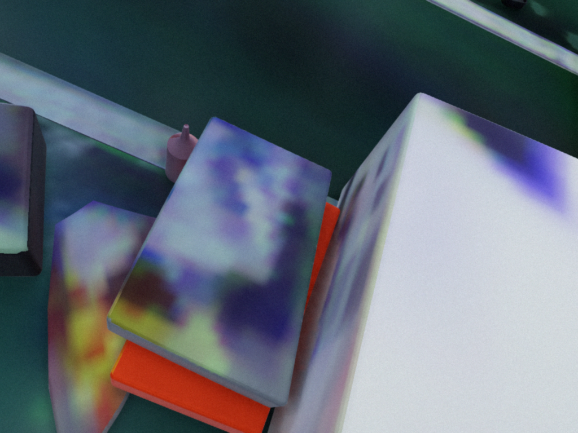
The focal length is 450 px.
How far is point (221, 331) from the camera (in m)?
0.281
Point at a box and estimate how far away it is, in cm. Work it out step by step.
Pixel: (211, 242)
Edge pixels: (155, 220), (307, 292)
Apparent size = √((307 − 155)² + (292 − 220)²) = 168 px
Actual size ≈ 11.5 cm
Distance = focal length × actual size / apparent size = 450 × 11.5 / 168 = 30.8 cm
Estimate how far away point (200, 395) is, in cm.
29.1
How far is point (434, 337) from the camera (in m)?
0.245
